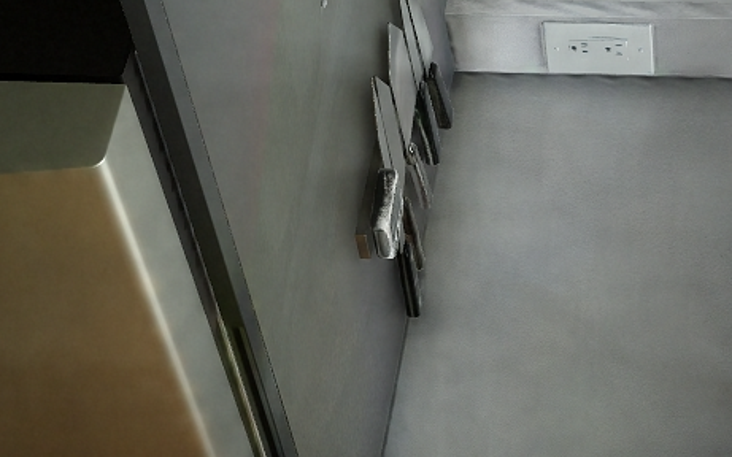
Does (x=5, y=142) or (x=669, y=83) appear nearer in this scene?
(x=5, y=142)

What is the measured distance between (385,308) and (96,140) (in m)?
0.852

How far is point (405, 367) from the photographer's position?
7.576 feet

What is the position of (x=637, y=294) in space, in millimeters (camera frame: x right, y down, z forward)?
(292, 71, 2326)

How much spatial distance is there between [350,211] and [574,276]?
391mm

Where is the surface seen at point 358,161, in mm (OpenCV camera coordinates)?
(-8, -65, 2076)

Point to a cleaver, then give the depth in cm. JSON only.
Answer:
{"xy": [400, 92], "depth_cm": 220.1}

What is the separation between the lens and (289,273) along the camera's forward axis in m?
1.836

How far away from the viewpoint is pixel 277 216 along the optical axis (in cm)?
178.5

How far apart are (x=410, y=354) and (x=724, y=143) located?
1.449 feet

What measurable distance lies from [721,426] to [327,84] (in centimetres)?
58.4

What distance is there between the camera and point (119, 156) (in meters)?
1.436

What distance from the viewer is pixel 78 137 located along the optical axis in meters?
1.420

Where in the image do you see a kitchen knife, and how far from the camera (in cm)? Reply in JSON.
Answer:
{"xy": [423, 40], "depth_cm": 230.7}

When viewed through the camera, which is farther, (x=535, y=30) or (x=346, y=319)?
(x=535, y=30)

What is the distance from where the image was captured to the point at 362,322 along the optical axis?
213.0 centimetres

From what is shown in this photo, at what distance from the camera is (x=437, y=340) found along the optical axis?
232.5 cm

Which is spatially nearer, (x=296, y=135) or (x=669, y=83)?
(x=296, y=135)

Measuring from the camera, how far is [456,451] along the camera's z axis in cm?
223.5
